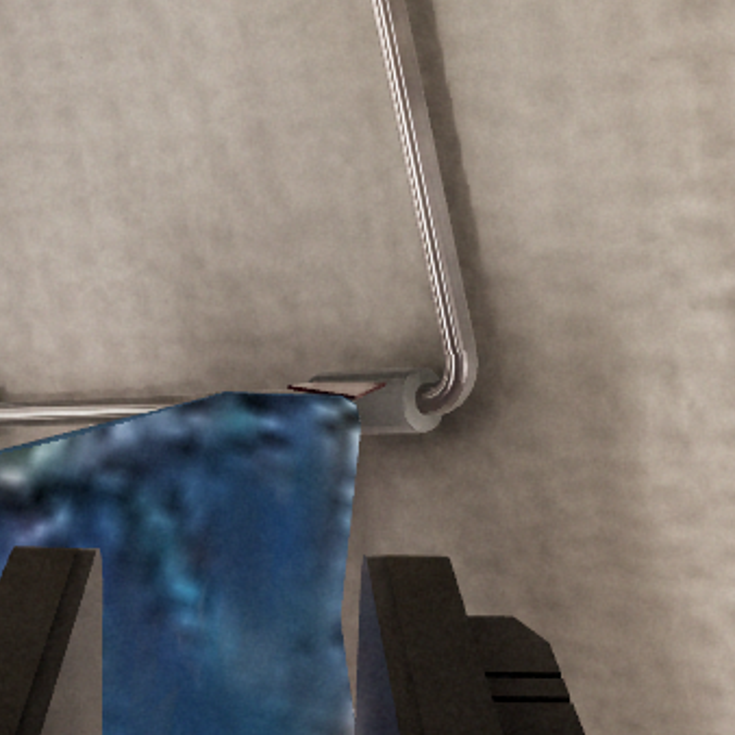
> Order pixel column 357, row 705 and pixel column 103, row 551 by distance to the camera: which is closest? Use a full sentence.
Weighing pixel column 357, row 705 against pixel column 103, row 551 for camera distance, the nearer is pixel column 357, row 705.
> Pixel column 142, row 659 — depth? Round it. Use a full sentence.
Along the camera's viewing axis, pixel column 142, row 659 is 23 centimetres out.
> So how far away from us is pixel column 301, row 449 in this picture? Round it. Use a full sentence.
The depth of pixel column 301, row 449 is 23 centimetres.
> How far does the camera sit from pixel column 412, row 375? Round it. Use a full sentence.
The range from the camera to pixel column 412, row 375 is 27 centimetres.
